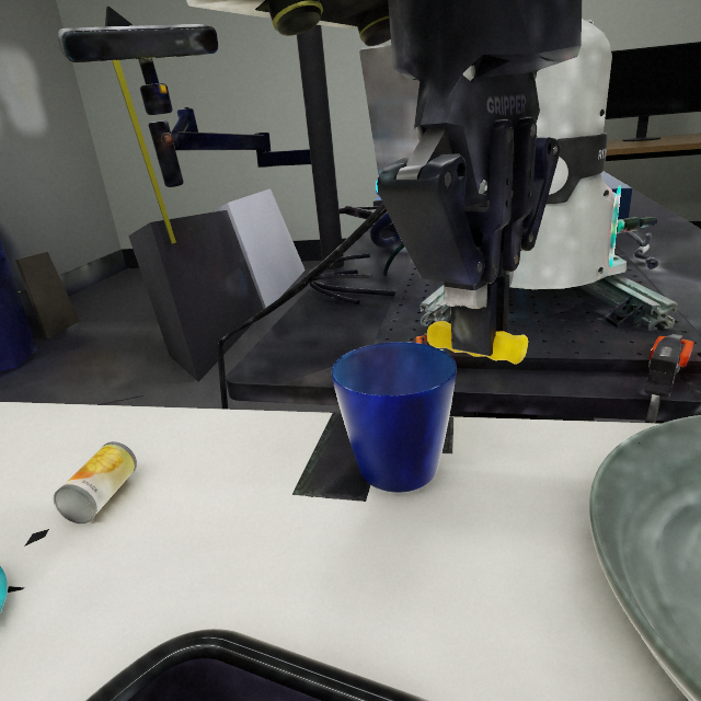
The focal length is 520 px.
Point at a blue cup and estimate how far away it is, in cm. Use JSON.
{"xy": [390, 427], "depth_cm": 29.9}
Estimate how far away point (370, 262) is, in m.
0.86
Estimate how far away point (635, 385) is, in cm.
43.2
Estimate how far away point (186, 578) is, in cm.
28.4
